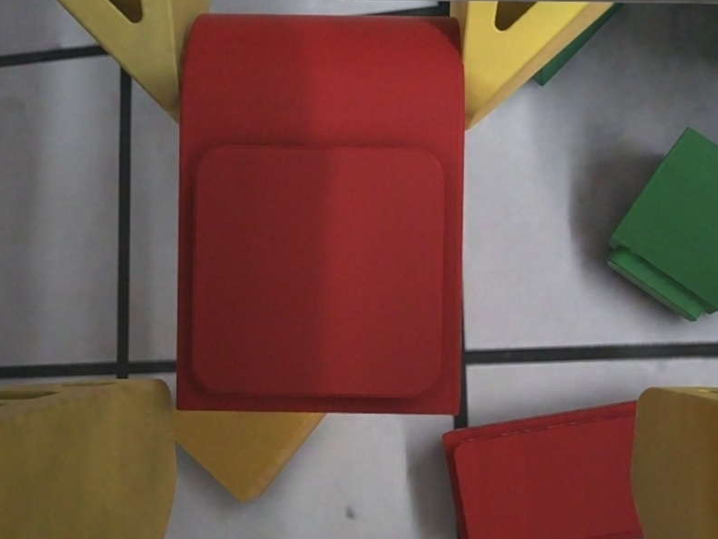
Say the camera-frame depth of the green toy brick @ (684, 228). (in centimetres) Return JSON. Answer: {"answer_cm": 21.8}
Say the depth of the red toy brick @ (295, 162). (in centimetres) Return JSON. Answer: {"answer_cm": 9.7}
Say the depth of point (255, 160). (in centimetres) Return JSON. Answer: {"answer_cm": 9.7}
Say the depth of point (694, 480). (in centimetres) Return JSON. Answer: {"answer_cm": 8.9}
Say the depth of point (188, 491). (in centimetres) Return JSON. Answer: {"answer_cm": 26.3}
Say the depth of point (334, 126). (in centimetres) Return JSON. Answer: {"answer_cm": 10.1}
